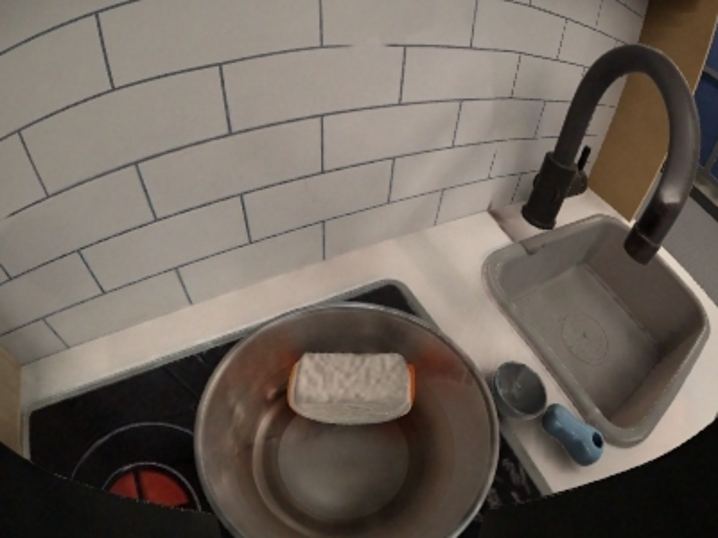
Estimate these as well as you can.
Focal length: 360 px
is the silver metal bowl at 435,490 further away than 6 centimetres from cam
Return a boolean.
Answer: True
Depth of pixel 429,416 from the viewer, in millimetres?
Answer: Somewhere near 172 millimetres.
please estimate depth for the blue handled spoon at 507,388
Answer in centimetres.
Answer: Maybe 19.7 centimetres.
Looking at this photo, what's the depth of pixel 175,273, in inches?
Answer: That's 8.0 inches.
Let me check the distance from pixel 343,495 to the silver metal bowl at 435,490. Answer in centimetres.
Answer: It's about 4.4 centimetres.
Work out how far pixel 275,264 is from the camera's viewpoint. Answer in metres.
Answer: It's about 0.242 metres away.
